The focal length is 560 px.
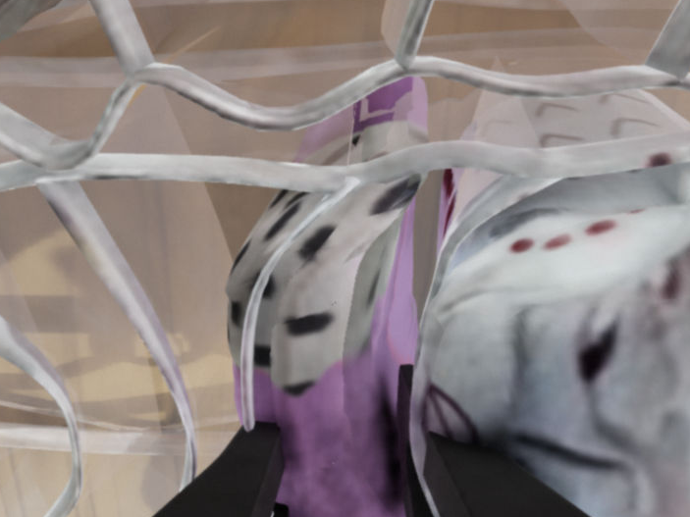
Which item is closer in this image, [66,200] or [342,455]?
[66,200]

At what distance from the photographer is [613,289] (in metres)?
0.065

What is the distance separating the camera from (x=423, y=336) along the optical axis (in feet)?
0.266

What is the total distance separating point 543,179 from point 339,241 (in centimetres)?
2.9

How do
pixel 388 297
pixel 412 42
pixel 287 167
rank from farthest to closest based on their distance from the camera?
pixel 388 297 → pixel 287 167 → pixel 412 42

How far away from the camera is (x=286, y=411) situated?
8.6 centimetres

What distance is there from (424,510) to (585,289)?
2.02 inches

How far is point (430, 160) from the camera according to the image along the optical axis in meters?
0.078

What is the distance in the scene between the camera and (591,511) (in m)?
0.079

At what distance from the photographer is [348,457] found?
0.096 m

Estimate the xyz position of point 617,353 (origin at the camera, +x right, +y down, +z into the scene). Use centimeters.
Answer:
(3.1, 1.1, 6.5)

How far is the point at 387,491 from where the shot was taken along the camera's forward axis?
103mm

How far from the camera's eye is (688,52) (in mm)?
63

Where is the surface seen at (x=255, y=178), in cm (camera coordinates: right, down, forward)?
(-1.2, -1.1, 7.7)

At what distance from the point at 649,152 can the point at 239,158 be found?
5.6cm

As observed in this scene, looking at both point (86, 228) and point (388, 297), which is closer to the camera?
point (86, 228)

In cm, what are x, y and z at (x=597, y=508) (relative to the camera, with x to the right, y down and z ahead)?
(3.6, 3.5, 7.9)

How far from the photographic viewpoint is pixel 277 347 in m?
0.082

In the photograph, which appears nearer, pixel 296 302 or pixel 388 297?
pixel 296 302

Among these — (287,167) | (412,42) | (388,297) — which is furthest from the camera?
(388,297)

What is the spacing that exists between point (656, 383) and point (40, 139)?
0.080m

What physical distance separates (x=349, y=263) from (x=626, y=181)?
0.149 feet

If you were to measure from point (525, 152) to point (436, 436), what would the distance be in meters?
0.042
